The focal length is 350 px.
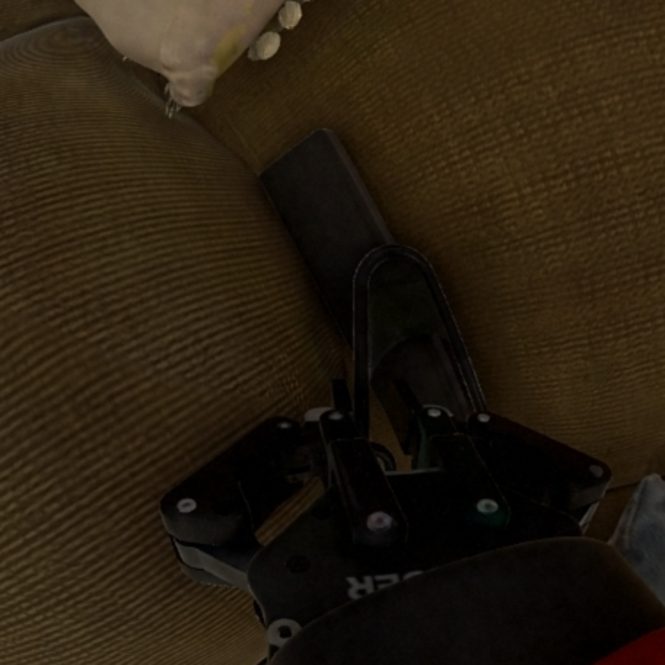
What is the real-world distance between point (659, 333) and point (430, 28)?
17.6 centimetres

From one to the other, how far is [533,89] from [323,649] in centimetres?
18.2

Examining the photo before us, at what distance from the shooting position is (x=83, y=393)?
0.09 meters

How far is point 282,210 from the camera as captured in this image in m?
0.19

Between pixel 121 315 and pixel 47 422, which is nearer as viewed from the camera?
pixel 47 422

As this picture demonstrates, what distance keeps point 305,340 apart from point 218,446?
7.6 cm

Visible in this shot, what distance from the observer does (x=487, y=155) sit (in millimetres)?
131

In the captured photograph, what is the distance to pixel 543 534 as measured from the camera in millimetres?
63

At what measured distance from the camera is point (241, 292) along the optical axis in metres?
0.15

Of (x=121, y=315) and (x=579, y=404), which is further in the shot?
(x=579, y=404)

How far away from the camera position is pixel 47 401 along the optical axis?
8.4cm

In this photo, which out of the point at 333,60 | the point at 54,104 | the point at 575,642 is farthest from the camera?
the point at 333,60

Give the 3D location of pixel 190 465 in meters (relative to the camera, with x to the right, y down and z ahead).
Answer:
(-0.051, 0.046, 0.110)

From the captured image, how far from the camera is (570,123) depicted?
10.2 cm

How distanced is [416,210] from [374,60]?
0.273 feet

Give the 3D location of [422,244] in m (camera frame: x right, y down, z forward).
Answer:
(0.047, -0.047, 0.175)

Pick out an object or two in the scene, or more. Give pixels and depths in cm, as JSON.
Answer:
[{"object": "dark grey block", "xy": [311, 178], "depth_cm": 17.0}]

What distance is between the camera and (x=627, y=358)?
0.12 m
